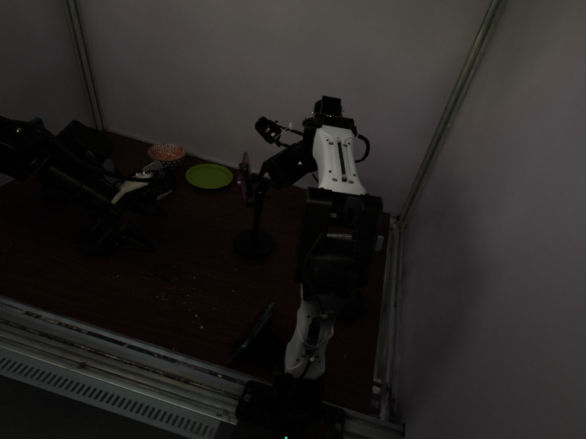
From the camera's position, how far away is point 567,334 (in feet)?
0.97

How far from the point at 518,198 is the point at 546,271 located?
145mm

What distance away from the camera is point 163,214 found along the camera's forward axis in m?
0.74

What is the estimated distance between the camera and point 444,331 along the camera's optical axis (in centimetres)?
58.8

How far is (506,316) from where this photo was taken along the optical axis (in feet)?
1.33

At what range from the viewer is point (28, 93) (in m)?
1.11

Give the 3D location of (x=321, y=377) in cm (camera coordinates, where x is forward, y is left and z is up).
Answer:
(54.1, -4.7, -25.2)

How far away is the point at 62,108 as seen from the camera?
123.9 centimetres

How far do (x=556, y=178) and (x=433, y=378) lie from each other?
387mm

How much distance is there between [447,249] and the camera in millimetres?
698

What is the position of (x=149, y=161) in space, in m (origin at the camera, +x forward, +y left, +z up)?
(1.240, 0.489, 0.200)

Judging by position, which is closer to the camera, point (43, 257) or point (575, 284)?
point (575, 284)

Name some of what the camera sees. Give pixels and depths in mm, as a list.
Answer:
- green plate (198, 175): 1202 mm
- black round base stand (246, 242): 963 mm
- phone (246, 338): 673 mm

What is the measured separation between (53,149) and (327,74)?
0.74 m

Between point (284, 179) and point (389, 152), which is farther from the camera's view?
point (389, 152)

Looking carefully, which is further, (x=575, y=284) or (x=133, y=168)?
(x=133, y=168)

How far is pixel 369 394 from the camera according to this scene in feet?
2.27

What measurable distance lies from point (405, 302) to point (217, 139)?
33.98 inches
